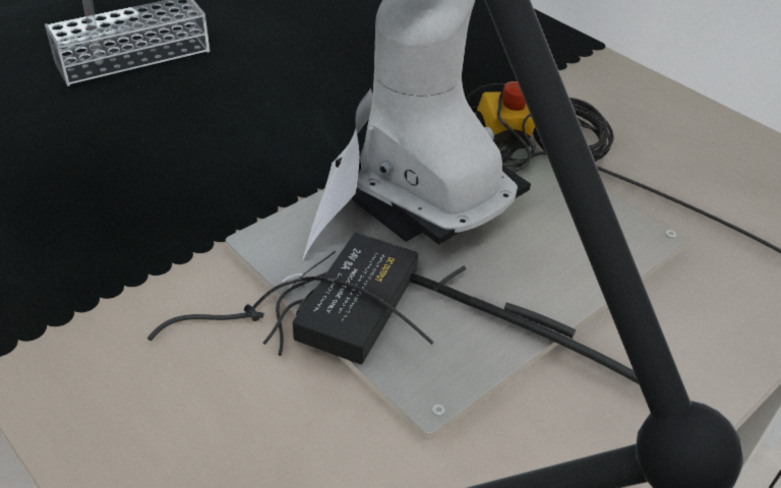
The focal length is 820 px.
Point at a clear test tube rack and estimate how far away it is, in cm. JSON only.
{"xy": [157, 44], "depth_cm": 140.7}
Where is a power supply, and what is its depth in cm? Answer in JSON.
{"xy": [352, 332], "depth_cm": 93.8}
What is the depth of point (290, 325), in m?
1.005
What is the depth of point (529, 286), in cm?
105.1
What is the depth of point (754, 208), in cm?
120.6
